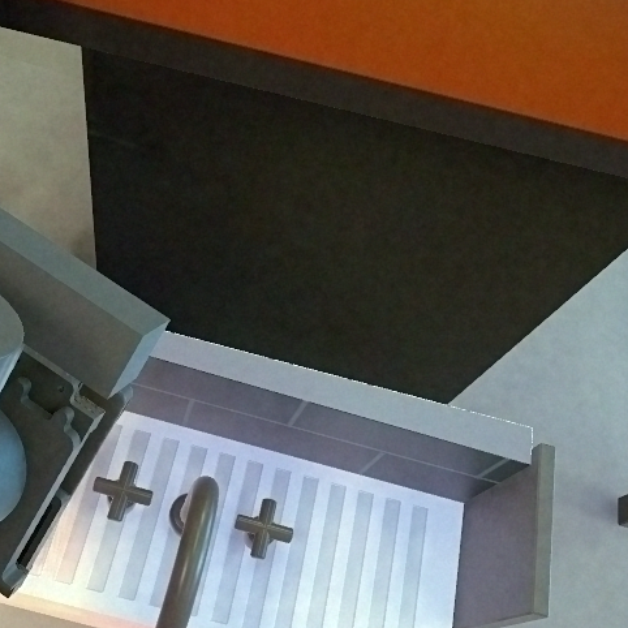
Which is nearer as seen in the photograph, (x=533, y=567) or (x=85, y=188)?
(x=533, y=567)

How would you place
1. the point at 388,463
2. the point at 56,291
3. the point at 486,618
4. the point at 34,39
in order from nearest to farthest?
the point at 56,291
the point at 486,618
the point at 388,463
the point at 34,39

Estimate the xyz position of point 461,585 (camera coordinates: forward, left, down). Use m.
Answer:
(0.511, -0.090, 0.165)

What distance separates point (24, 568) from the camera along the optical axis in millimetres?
332

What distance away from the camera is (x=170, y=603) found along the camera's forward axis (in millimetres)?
373

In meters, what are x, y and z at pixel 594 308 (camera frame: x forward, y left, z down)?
(1.314, -0.442, -0.010)

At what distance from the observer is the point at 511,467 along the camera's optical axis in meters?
0.467

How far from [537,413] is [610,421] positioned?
0.378ft

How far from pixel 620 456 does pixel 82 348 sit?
110.0cm

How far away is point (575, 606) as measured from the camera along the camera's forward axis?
1.098 metres

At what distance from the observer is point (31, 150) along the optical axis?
119.3 centimetres

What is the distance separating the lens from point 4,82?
1232mm

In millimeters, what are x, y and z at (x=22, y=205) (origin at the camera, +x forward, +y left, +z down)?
(1152, 417, -156)

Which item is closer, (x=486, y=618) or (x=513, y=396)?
(x=486, y=618)

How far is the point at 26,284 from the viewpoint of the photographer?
10.10 inches

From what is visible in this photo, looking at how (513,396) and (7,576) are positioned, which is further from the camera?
(513,396)

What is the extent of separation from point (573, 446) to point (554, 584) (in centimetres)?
19.9

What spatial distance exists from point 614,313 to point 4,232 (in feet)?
3.946

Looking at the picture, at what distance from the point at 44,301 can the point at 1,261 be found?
1.9 centimetres

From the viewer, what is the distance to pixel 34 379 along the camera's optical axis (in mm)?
304

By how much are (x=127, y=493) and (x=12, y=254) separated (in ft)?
0.795

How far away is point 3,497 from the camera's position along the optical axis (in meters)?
0.291

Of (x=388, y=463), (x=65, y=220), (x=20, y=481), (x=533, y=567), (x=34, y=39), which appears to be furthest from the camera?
(x=34, y=39)
